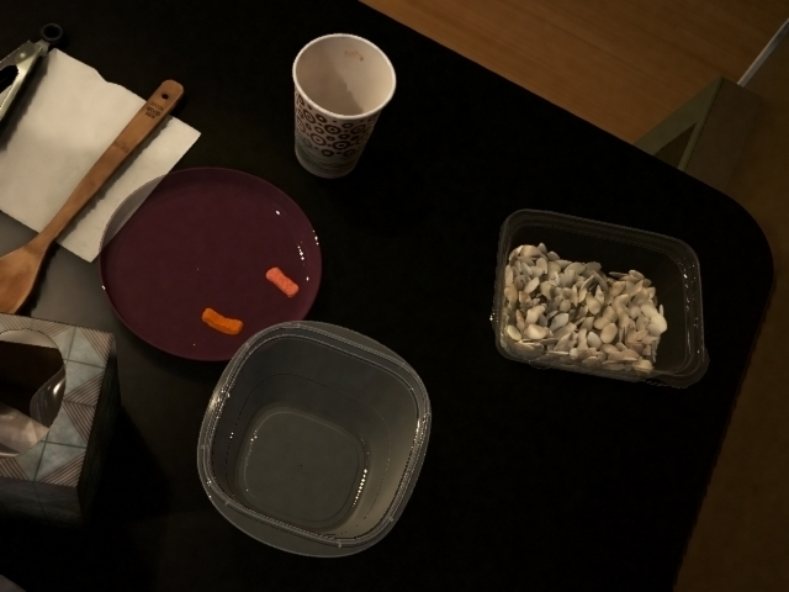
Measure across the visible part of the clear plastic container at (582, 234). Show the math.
Physical size ≈ 18.8 cm
Edges: (494, 282), (702, 312)
Apparent size = √((702 − 494)² + (312 − 282)²) = 210 px
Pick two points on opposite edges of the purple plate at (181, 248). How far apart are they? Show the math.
Physical size ≈ 18.4 cm
Edges: (114, 312), (300, 209)
Apparent size = √((300 − 114)² + (312 − 209)²) = 213 px
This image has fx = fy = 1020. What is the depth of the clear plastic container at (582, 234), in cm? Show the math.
Distance = focal length × physical size / apparent size = 1020 × 18.8 / 210 = 91.3 cm
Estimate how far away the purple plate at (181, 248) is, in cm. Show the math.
Distance = focal length × physical size / apparent size = 1020 × 18.4 / 213 = 88.1 cm
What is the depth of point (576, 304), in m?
0.90
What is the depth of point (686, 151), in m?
1.50
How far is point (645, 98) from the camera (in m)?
2.06
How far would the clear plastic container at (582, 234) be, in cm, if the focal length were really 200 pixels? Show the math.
Distance = focal length × physical size / apparent size = 200 × 18.8 / 210 = 17.9 cm
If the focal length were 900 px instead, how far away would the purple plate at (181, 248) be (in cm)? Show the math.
Distance = focal length × physical size / apparent size = 900 × 18.4 / 213 = 77.7 cm
